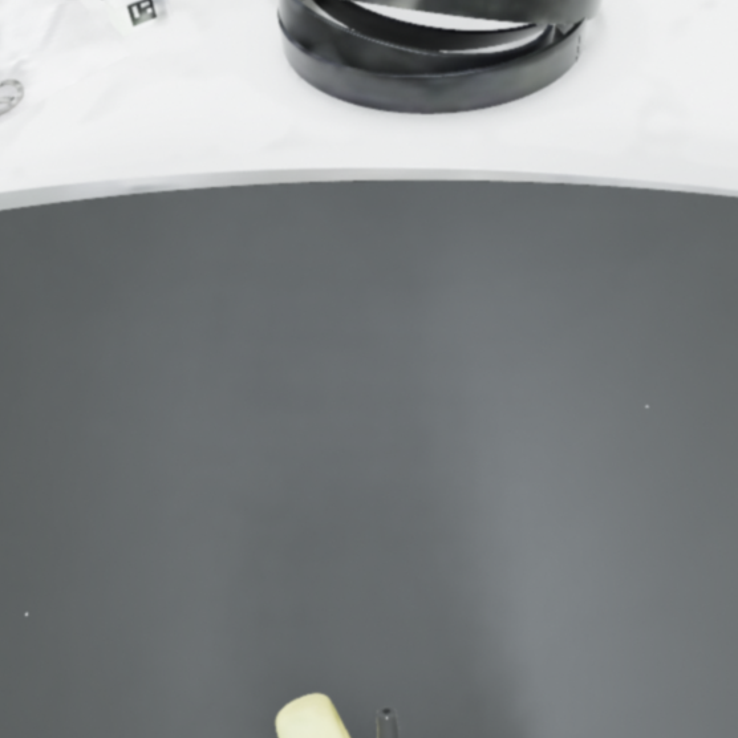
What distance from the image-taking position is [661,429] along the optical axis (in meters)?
0.308

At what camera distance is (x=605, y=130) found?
0.443 meters

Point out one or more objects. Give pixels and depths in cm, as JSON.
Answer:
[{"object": "black hoops", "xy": [432, 93], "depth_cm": 44.4}]

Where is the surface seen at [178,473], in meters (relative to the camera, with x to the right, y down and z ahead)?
(-0.076, 0.040, 0.315)

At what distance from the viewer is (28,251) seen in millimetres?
396

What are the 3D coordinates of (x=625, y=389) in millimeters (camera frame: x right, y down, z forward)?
(104, 7, 320)

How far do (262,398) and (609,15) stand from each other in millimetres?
379

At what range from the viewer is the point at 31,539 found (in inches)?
11.98

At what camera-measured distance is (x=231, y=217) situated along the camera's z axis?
1.286ft

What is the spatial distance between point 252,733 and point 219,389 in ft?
0.463

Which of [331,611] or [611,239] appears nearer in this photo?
[331,611]

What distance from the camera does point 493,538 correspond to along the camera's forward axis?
28.8 centimetres

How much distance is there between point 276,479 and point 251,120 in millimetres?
250

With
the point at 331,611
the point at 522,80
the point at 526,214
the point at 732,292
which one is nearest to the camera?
the point at 331,611

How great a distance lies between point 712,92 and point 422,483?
0.334 m

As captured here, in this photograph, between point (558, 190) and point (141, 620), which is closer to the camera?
point (141, 620)

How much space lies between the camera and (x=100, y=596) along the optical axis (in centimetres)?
28.8

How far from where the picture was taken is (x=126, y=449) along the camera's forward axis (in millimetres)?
323
